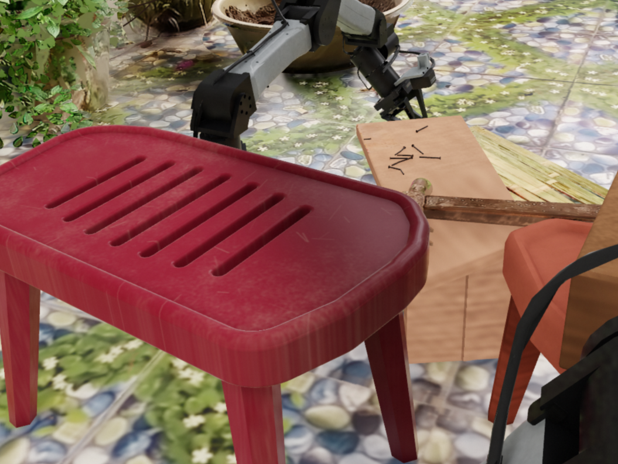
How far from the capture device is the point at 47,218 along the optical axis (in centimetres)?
78.9

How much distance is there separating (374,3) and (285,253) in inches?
67.71

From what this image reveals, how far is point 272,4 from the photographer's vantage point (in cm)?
232.4

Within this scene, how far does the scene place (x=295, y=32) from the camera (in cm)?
127.9

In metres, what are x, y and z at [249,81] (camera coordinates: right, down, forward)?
(-0.090, -0.230, 1.172)

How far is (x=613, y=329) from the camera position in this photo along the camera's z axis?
0.31 metres

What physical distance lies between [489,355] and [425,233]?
0.38 meters

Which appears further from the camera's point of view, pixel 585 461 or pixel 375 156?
pixel 375 156

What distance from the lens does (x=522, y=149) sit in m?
1.55

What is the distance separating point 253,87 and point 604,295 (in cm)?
73.1

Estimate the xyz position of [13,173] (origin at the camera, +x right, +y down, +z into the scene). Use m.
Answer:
(-0.344, -0.068, 0.887)

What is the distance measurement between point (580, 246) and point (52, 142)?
62.9cm

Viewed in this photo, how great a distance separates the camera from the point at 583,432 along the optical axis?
28.4 centimetres

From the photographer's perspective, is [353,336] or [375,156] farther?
[375,156]

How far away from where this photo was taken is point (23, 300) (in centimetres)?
86.8

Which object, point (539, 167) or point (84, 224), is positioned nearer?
point (84, 224)

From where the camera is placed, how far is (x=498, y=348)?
103.2 cm
